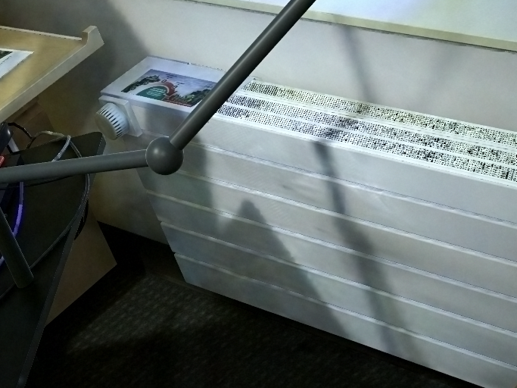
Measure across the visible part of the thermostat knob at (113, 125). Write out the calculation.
True span: about 6.2 cm
Opposite edges: (101, 108), (121, 135)
Apparent span = sqrt((121 - 101)^2 + (135 - 108)^2) = 34 px
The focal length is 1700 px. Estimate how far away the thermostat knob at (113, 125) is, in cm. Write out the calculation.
Depth = focal length * true span / apparent span = 1700 * 6.2 / 34 = 310.0 cm
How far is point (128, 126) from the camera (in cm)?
305.8
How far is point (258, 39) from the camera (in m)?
1.85
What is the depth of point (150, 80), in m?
3.06
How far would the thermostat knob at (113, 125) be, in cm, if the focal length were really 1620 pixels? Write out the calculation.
Depth = focal length * true span / apparent span = 1620 * 6.2 / 34 = 295.4 cm
